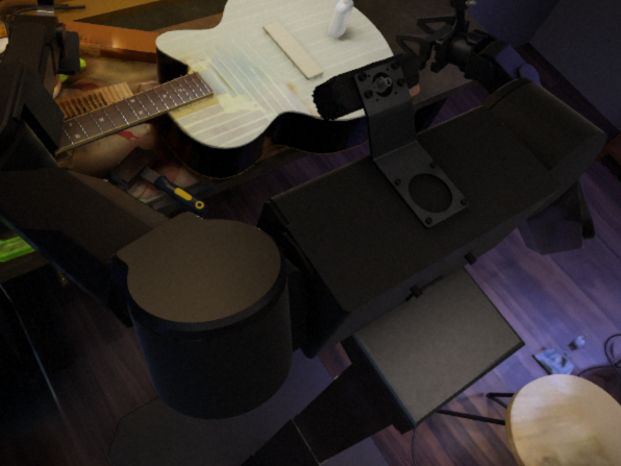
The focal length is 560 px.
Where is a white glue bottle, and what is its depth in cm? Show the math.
Pixel: (334, 30)
Endpoints: (334, 37), (345, 4)
Apparent span = √((345 - 334)² + (37 - 4)²) = 35 px
True span ≈ 7.2 cm
Distance from the camera = focal length × true span / apparent span = 560 × 7.2 / 35 = 115.2 cm
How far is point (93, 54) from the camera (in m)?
1.128
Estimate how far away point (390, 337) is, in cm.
53.3
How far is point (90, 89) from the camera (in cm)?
108.8
